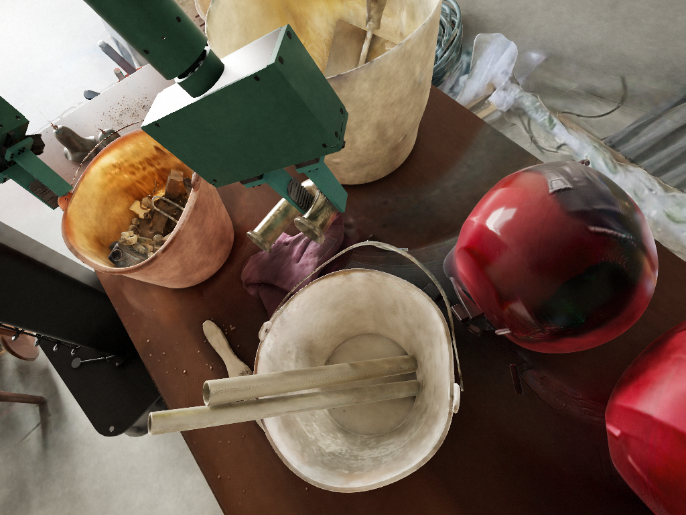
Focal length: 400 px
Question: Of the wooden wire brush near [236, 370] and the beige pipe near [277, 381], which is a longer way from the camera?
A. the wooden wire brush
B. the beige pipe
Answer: A. the wooden wire brush

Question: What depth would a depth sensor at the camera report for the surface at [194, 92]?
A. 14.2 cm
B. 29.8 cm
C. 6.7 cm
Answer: B. 29.8 cm

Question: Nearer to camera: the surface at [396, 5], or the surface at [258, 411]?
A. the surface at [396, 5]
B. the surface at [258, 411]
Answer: B. the surface at [258, 411]

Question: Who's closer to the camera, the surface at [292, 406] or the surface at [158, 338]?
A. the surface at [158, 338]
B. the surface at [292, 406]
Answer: B. the surface at [292, 406]

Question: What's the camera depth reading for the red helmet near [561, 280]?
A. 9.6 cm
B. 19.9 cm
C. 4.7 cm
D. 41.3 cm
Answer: D. 41.3 cm

